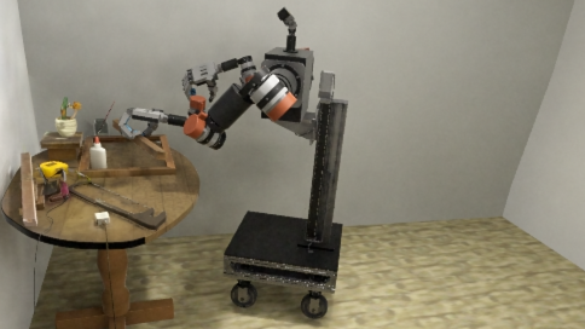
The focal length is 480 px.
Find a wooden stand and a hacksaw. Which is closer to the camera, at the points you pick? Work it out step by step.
Wooden stand: pixel (58, 151), depth ≈ 216.2 cm
Hacksaw: pixel (145, 217), depth ≈ 169.4 cm
Compare the depths: 169.4 < 216.2
Closer to the camera: hacksaw
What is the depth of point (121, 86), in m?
2.65
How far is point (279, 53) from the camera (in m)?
2.06
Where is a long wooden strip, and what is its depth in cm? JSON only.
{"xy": [25, 175], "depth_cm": 181.1}
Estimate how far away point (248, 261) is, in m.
2.33
